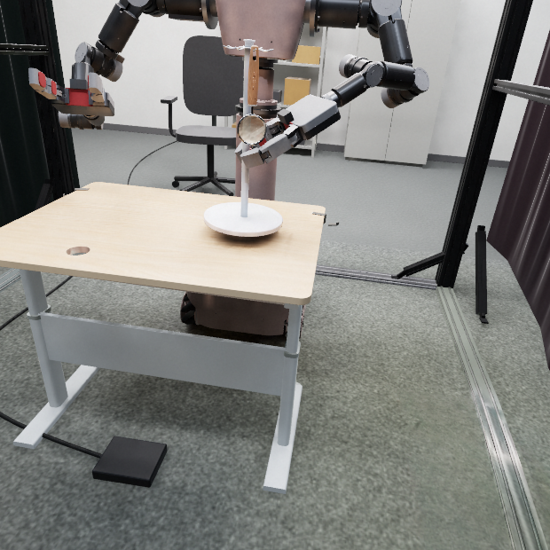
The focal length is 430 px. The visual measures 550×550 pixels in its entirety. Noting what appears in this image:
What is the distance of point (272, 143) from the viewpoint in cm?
100.1

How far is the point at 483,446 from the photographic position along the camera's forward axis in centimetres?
132.4

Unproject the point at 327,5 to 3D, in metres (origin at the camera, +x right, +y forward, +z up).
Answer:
(0.166, 1.303, 0.843)

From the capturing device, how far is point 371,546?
3.431 feet

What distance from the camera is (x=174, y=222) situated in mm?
1188

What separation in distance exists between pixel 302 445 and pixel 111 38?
1.430 metres

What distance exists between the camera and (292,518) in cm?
109.9

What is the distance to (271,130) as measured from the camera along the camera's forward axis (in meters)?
1.095

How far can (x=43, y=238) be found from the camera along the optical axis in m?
1.048

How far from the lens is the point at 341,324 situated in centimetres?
187.3

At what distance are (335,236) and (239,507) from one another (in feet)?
6.256

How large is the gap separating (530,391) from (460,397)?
28.5cm

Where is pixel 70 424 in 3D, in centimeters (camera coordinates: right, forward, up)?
(-61.7, 132.5, -45.1)

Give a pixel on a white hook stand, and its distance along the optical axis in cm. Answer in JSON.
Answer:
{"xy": [220, 216], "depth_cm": 112.0}

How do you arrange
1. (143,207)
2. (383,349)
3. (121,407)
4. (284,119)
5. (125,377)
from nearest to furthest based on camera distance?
(284,119)
(143,207)
(121,407)
(125,377)
(383,349)

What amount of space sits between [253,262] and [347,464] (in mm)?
680

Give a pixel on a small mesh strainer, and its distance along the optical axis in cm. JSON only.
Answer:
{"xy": [248, 135], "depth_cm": 100.1}

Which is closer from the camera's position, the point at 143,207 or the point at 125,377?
the point at 143,207

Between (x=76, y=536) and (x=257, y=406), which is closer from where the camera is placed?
(x=76, y=536)
